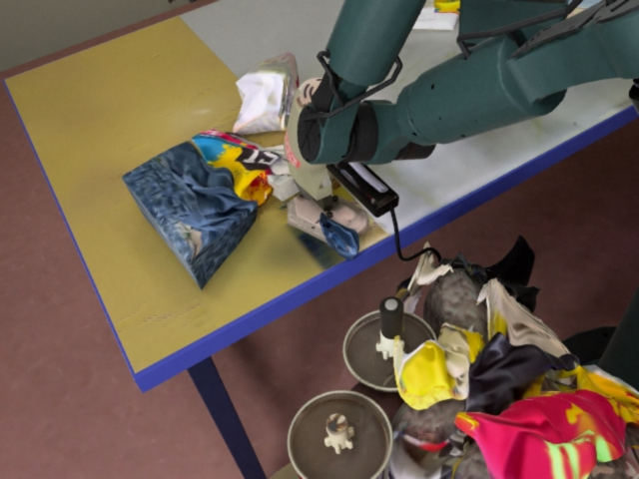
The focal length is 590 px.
Estimate the distance between the camera and the point at column 558, row 138. Roughly is fine.
=> approximately 94 cm
In this picture, how far from the camera is the point at column 380, row 417? Roughly is fine.
=> approximately 66 cm
Depth comparison between the point at column 153, row 130 and the blue cloth at pixel column 337, row 239: which is farther?
=> the point at column 153, row 130
